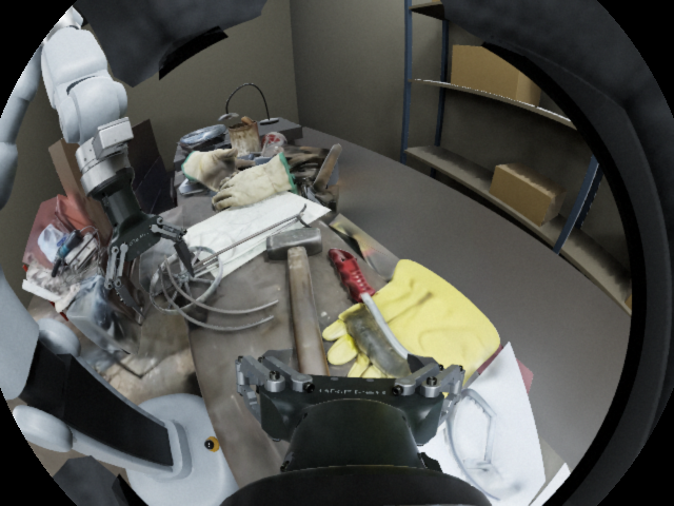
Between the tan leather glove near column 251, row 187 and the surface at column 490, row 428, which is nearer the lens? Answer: The surface at column 490, row 428
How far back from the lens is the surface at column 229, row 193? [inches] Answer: Approximately 22.7 inches
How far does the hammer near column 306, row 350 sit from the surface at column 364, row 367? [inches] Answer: Approximately 2.9 inches
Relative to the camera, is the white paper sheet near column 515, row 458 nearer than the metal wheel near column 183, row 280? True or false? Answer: True
